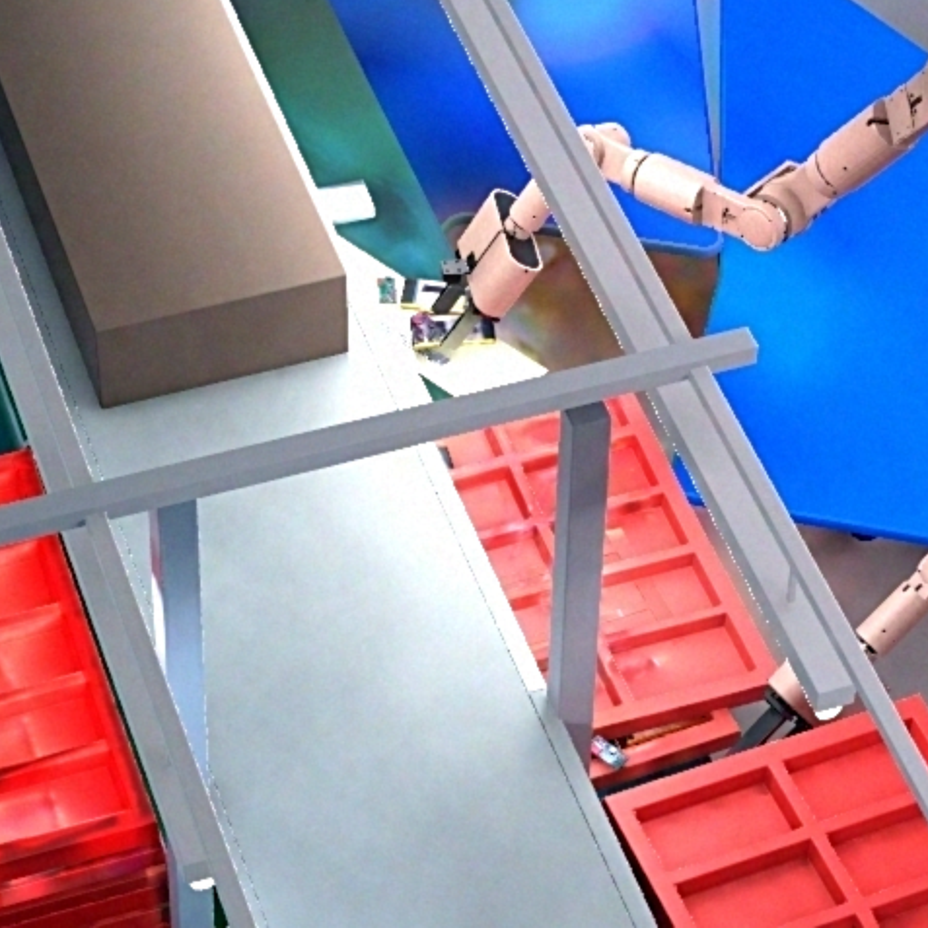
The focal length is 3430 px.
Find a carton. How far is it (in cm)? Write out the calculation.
Position in the image: (127, 207)
Edges: (17, 183), (262, 91)
Size in pixels = √((262 − 17)² + (183 − 91)²) = 262 px
True size ≈ 31.5 cm
Distance from the camera = focal length × true size ÷ size in pixels = 3430 × 31.5 ÷ 262 = 412.4 cm
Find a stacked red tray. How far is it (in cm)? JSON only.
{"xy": [125, 882], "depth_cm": 385.6}
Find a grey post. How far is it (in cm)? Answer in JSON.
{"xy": [574, 464], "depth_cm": 335.8}
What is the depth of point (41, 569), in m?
4.093
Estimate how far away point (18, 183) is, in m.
4.201
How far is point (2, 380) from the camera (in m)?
4.584
